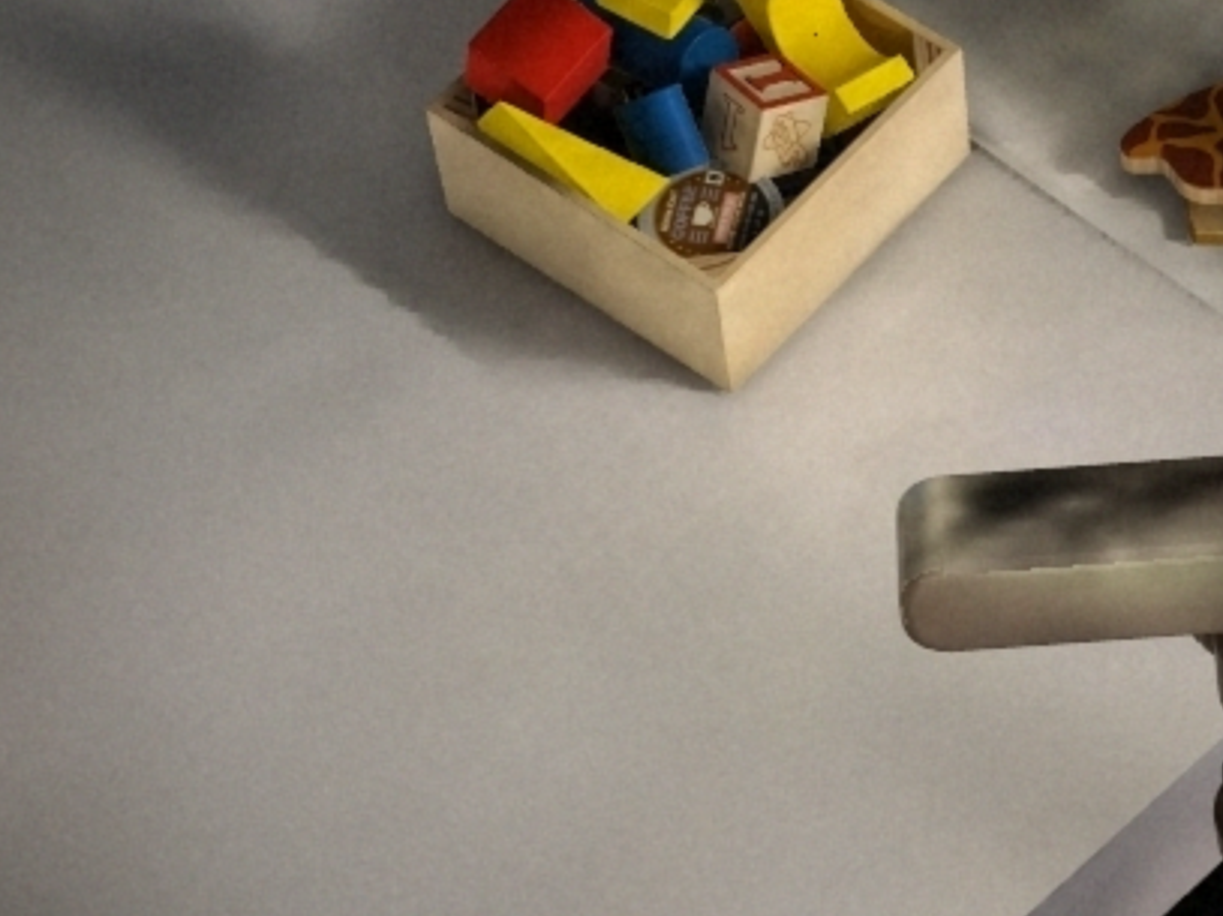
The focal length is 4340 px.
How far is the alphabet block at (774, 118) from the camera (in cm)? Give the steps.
True span ≈ 4.2 cm
Opposite edges: (703, 106), (822, 127)
Apparent span = sqrt((822 - 703)^2 + (127 - 106)^2) = 121 px
Distance from the camera = focal length * true span / apparent span = 4340 * 4.2 / 121 = 150.6 cm
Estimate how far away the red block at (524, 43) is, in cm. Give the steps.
True span ≈ 4.3 cm
Opposite edges: (493, 15), (581, 95)
Apparent span = sqrt((581 - 493)^2 + (95 - 15)^2) = 119 px
Distance from the camera = focal length * true span / apparent span = 4340 * 4.3 / 119 = 156.8 cm
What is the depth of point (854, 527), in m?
1.469
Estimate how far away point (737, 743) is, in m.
1.421
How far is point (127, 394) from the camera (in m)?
1.505
